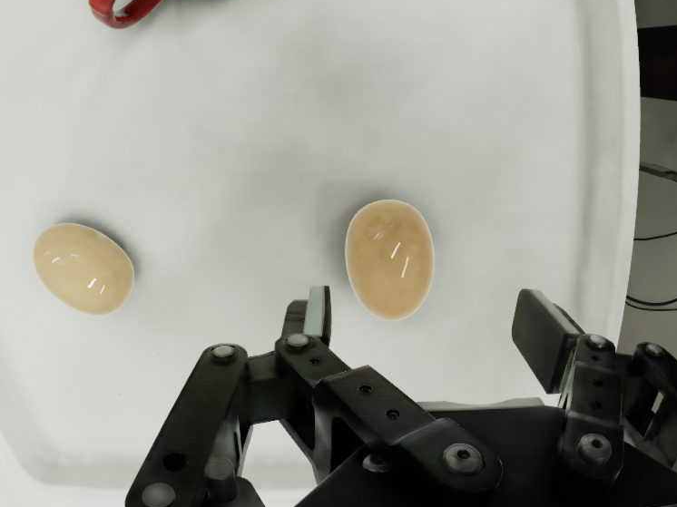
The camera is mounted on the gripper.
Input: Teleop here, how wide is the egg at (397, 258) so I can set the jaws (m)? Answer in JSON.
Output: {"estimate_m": 0.043}
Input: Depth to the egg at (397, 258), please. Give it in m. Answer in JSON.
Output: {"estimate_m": 0.206}
